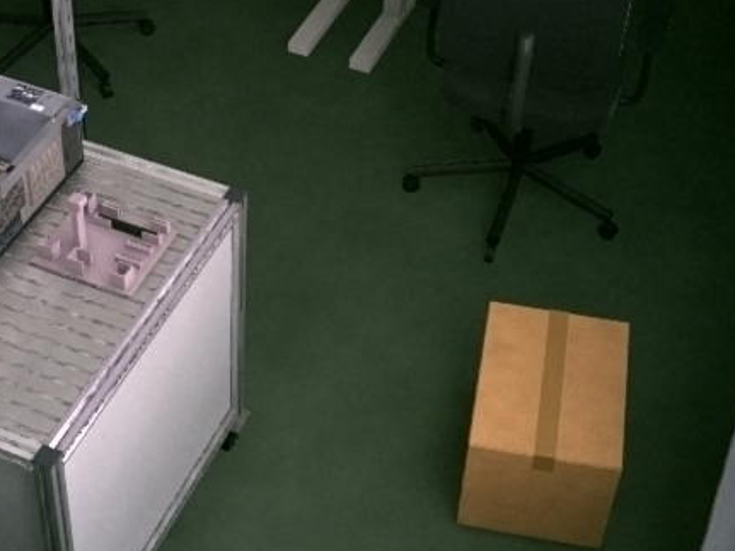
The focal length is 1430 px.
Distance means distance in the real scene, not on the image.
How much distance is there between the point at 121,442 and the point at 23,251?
0.429 meters

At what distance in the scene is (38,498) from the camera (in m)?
2.534

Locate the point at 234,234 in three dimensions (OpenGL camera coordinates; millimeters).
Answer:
(-284, 87, -3035)

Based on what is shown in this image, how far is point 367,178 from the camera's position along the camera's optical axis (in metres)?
4.295

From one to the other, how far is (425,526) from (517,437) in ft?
1.162

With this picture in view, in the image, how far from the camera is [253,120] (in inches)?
175.93

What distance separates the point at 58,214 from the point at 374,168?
5.187ft

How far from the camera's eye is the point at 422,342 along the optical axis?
3.823 metres

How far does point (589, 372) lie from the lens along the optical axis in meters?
3.367

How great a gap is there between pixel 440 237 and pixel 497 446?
1052 millimetres

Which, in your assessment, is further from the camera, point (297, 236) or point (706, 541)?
point (297, 236)

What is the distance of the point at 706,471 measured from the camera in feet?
11.686

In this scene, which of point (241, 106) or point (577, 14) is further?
point (241, 106)

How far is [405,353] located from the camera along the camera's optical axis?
3.789m

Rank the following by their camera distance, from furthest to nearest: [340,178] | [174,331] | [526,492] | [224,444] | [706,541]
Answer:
[340,178] → [224,444] → [526,492] → [174,331] → [706,541]

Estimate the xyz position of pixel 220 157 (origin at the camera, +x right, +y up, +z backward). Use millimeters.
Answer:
(-447, 359, -4329)

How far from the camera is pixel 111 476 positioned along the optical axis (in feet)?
9.197
